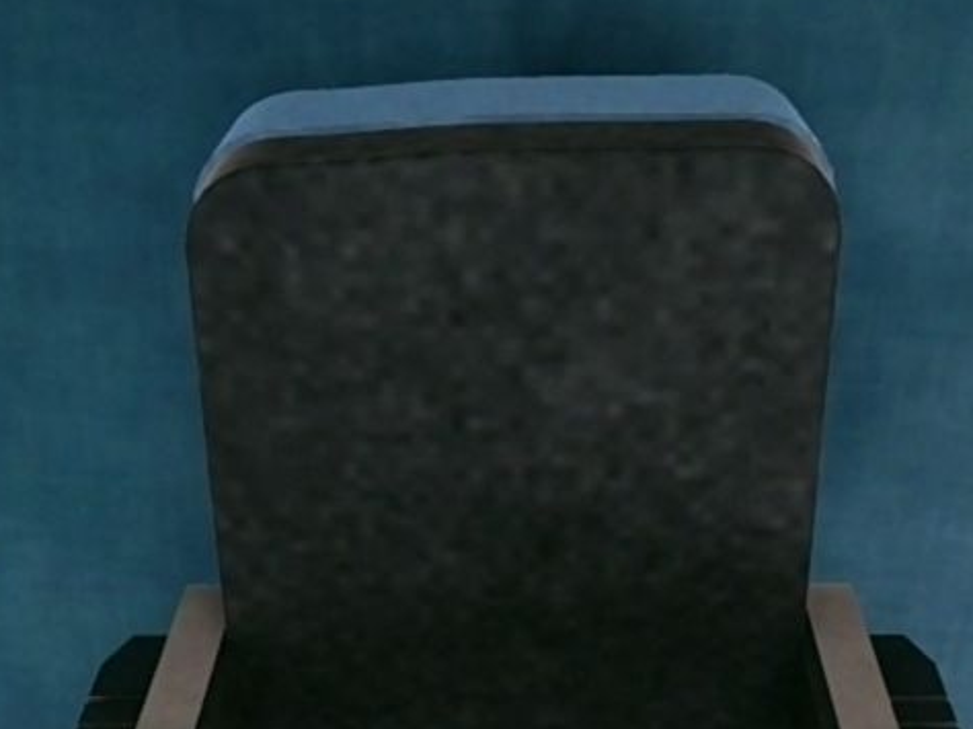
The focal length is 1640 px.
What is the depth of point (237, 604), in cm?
15.0
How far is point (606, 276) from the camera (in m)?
0.13
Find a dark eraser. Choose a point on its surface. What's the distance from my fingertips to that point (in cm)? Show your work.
Where the fingertips would meet: pixel (520, 680), depth: about 16.6 cm
Dark eraser: pixel (565, 590), depth: about 14.9 cm
Forward = object depth - fingertip depth = 14.9 - 16.6 = -1.7 cm
Right of the fingertips: about 0.4 cm
Down from the fingertips: about -0.9 cm
Distance = sqrt(forward^2 + right^2 + down^2) = sqrt((-1.7)^2 + 0.4^2 + (-0.9)^2) = 2.0 cm
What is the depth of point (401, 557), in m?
0.15
